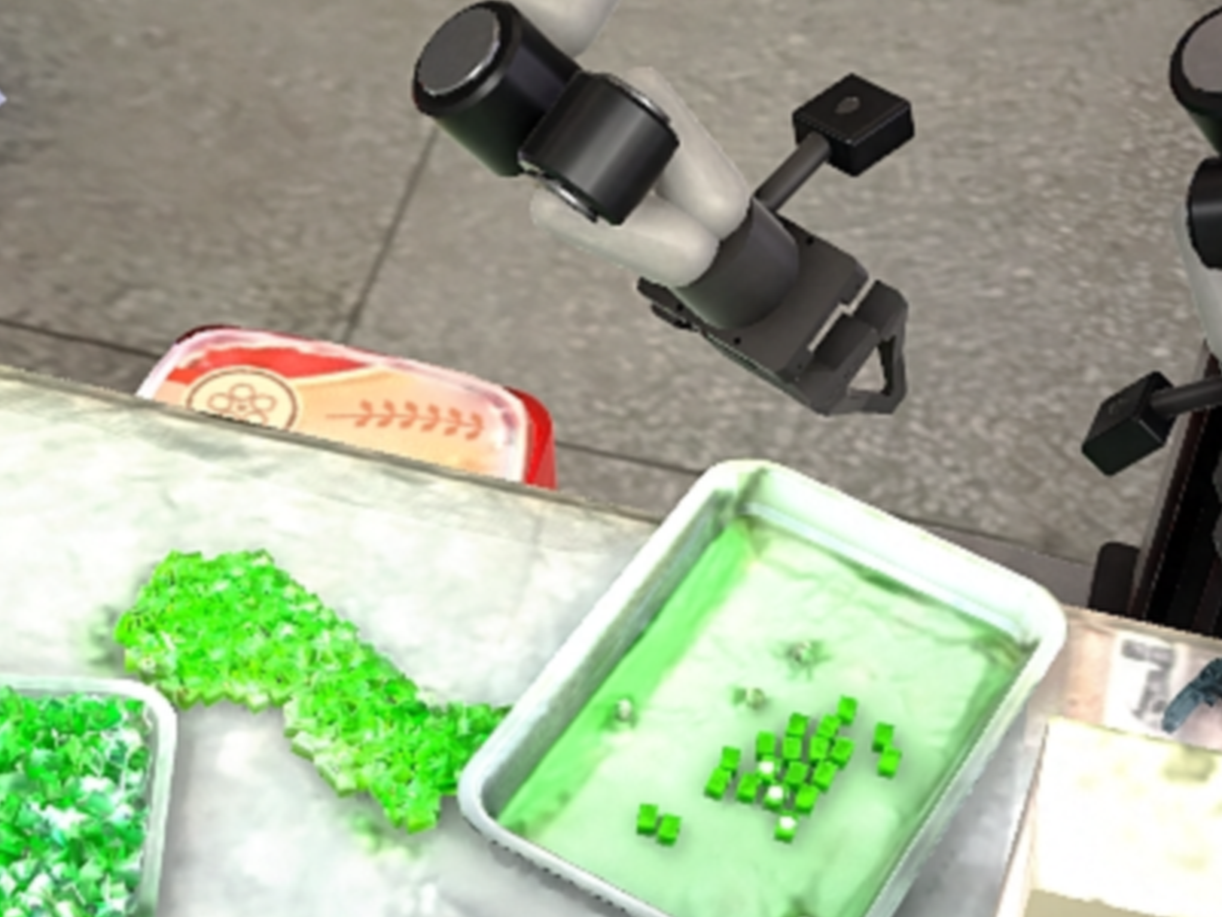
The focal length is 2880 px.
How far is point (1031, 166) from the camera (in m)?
3.01
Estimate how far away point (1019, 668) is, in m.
1.48
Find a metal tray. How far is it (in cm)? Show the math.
Position in the image: (632, 726)
Edge pixels: (595, 606), (947, 827)
Size in the image = sqrt((947 - 595)^2 + (827 - 606)^2) = 416 px
Actual size ≈ 21.1 cm
Depth = focal length * actual size / size in the image = 2880 * 21.1 / 416 = 146.1 cm
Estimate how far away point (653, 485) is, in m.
2.61
